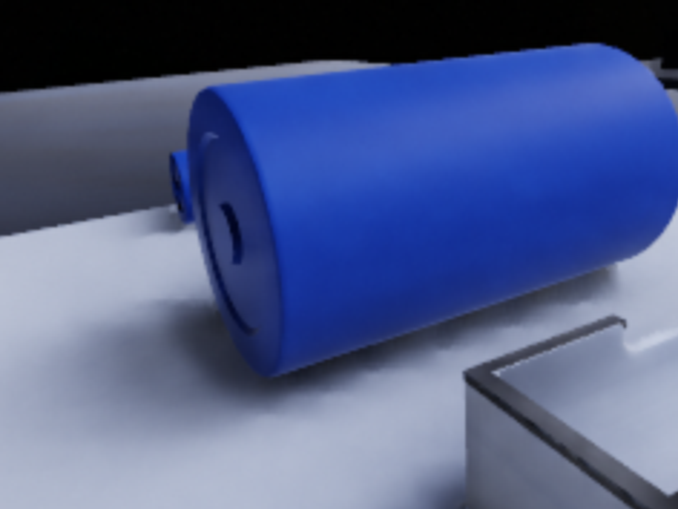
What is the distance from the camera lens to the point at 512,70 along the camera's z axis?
0.077 meters

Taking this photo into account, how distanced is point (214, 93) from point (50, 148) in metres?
0.223

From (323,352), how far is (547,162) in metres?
0.033

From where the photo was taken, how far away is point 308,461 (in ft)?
0.203

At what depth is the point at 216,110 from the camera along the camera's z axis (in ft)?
0.217

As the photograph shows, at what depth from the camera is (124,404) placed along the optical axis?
0.241 feet

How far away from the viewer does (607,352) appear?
2.15 inches

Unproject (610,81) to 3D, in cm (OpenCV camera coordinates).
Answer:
(3.5, -2.2, 7.9)

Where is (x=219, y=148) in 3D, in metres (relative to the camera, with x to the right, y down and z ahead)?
(-0.013, -0.012, 0.071)

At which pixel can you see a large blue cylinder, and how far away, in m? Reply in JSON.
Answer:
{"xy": [357, 202], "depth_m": 0.062}

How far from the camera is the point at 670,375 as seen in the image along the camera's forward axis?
0.196 feet

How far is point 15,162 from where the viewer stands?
239 millimetres

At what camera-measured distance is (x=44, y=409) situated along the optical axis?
2.91 inches

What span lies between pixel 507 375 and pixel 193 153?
1.90 inches

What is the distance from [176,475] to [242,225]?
25 millimetres
